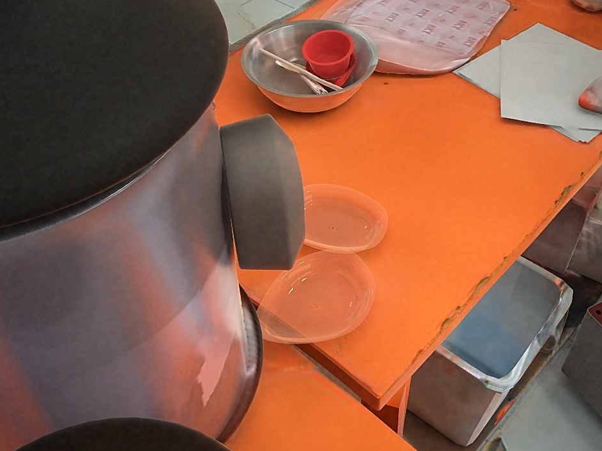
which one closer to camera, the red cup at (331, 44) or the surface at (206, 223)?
surface at (206, 223)
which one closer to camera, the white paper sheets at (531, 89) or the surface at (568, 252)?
white paper sheets at (531, 89)
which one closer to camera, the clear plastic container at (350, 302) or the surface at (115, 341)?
surface at (115, 341)
